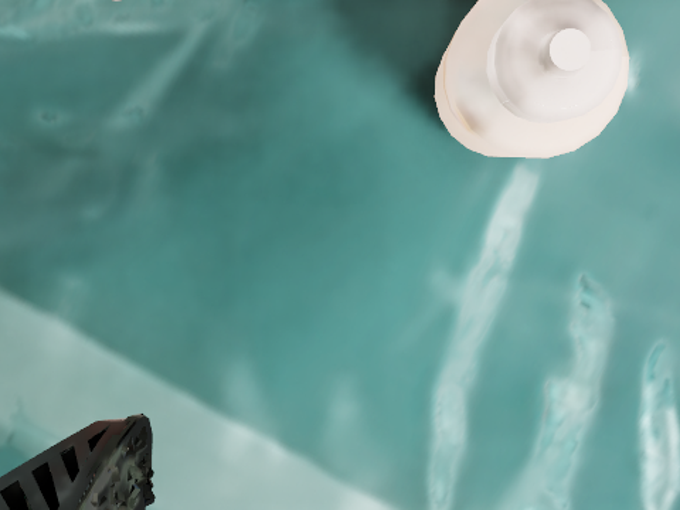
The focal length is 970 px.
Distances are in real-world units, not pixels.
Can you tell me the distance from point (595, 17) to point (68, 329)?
16.9 centimetres

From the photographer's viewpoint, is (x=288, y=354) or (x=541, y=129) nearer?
(x=541, y=129)

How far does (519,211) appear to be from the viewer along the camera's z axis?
259 millimetres

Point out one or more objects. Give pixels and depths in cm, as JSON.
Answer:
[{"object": "squeeze bottle", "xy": [493, 84], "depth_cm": 17.8}]

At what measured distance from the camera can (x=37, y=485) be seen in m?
0.08

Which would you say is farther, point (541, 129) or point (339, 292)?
point (339, 292)

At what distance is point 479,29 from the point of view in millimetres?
185

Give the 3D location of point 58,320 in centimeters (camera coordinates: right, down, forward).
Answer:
(-7.7, 1.8, 26.8)

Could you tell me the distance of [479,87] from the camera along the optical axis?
0.607ft

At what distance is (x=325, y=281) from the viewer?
0.863 ft

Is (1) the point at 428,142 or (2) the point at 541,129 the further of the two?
(1) the point at 428,142

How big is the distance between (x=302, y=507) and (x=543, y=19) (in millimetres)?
159

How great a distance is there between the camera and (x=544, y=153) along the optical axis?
19.0 centimetres

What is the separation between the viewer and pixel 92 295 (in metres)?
0.27

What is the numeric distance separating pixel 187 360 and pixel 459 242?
0.08 meters

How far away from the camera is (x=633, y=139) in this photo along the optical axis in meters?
0.26

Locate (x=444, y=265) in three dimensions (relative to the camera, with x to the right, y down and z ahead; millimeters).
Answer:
(28, 3, 261)
